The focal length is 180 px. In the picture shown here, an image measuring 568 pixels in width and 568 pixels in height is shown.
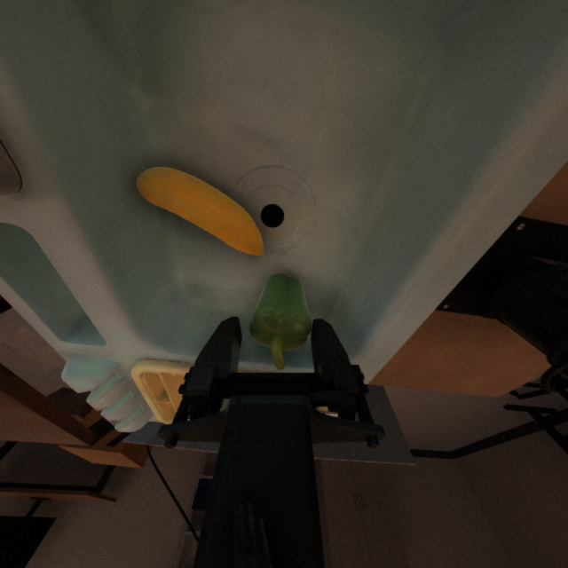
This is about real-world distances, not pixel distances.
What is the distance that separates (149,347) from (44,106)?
5.28 inches

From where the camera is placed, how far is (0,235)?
3.80 inches

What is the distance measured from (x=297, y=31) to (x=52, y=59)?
10.0 centimetres

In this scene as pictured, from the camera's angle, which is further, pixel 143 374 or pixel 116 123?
pixel 143 374

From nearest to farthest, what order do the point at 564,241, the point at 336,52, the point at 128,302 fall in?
the point at 336,52, the point at 128,302, the point at 564,241

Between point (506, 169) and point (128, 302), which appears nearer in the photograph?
point (506, 169)

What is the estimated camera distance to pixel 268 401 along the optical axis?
0.06 metres

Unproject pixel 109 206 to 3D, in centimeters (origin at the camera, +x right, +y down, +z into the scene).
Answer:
(-9.2, -4.1, 9.4)

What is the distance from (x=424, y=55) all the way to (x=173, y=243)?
0.621 feet

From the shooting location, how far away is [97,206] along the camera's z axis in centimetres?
8.7

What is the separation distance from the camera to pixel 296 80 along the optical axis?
0.307 ft

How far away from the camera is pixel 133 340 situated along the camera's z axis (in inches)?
5.14

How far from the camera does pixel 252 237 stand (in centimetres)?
12.2

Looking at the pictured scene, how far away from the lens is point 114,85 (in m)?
0.09

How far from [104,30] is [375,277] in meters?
0.18

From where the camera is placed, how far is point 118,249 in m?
0.10

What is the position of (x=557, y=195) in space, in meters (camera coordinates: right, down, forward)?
(0.319, -0.103, 0.207)
